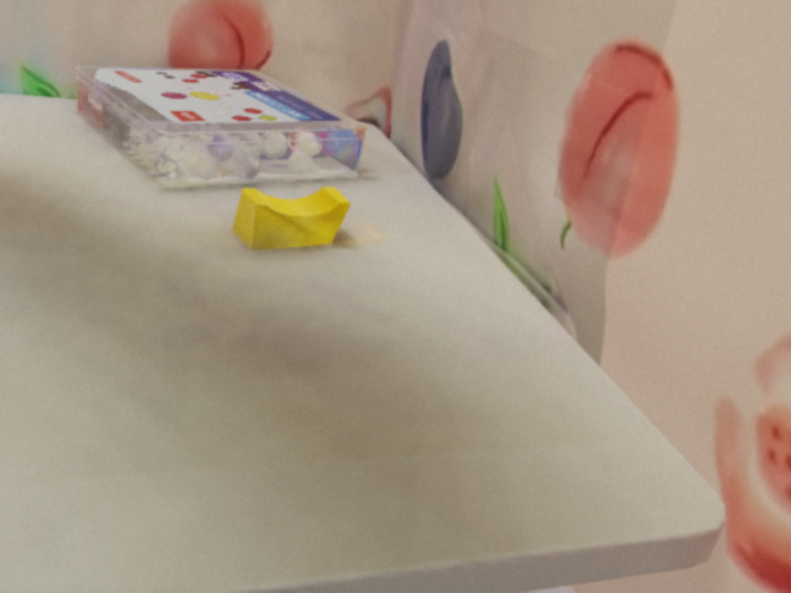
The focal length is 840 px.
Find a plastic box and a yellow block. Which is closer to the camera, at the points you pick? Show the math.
Plastic box: pixel (217, 120), depth ≈ 57.7 cm
Yellow block: pixel (312, 223), depth ≈ 48.7 cm
Comparison: 48.7 < 57.7
Answer: yellow block
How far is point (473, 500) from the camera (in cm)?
29.9
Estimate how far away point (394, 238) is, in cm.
52.7
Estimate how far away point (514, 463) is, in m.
0.324
